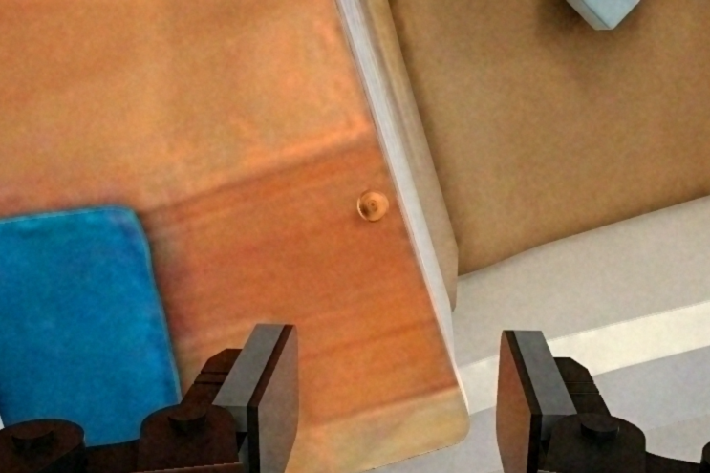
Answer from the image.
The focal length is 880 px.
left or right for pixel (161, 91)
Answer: Pretty sure it's left.
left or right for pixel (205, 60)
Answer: Pretty sure it's left.
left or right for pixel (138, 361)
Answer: Pretty sure it's left.
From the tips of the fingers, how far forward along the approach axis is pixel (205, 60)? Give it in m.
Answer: 0.044 m ahead.
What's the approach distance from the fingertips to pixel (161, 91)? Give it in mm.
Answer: About 44 mm, forward only.
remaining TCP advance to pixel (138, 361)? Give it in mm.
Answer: Pixel (138, 361) is 37 mm ahead.
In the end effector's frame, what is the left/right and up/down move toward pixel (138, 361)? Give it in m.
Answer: Go 0.059 m left and 0.011 m down.
